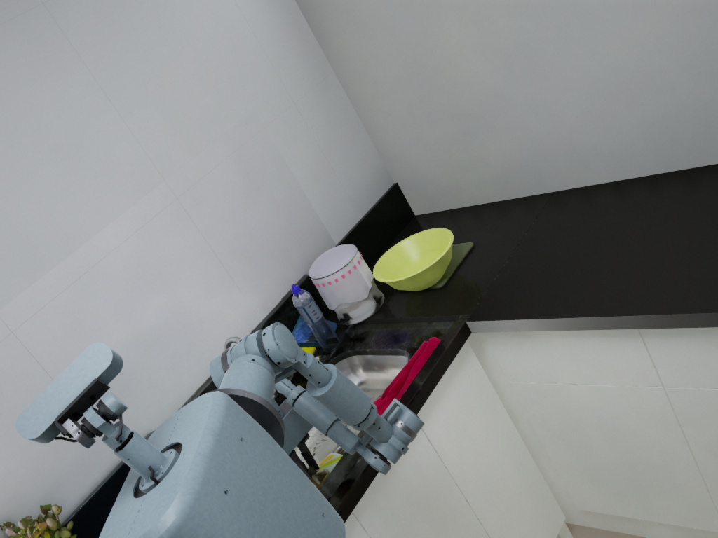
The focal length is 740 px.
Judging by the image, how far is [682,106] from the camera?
2006mm

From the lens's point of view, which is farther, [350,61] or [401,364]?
[350,61]

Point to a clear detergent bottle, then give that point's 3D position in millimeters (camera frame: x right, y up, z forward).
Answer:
[322,326], at (-111, -177, 2272)

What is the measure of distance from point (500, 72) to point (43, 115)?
129.7 centimetres

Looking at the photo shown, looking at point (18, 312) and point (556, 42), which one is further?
point (556, 42)

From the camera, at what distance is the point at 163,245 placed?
2.076m

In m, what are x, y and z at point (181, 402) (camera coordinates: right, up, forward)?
(-0.496, -0.374, 2.077)

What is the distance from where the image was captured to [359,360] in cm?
225.3

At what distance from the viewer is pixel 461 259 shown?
2.320 m

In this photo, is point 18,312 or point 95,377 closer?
point 95,377

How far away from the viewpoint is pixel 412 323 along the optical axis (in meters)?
2.200

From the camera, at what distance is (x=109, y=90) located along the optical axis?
1.996m

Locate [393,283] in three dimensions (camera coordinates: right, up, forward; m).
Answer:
(0.102, -0.043, 2.227)

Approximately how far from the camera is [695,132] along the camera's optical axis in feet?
6.667

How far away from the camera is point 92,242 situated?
193.0cm

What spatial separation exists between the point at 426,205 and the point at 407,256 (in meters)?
0.424

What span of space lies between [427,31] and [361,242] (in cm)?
74.5

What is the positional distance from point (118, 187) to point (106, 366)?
1108mm

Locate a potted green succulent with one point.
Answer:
(38,528)

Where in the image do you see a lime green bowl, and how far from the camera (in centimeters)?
(432, 260), 236.7 centimeters

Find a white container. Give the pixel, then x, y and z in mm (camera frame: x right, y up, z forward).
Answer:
(344, 272), at (-44, -10, 2254)
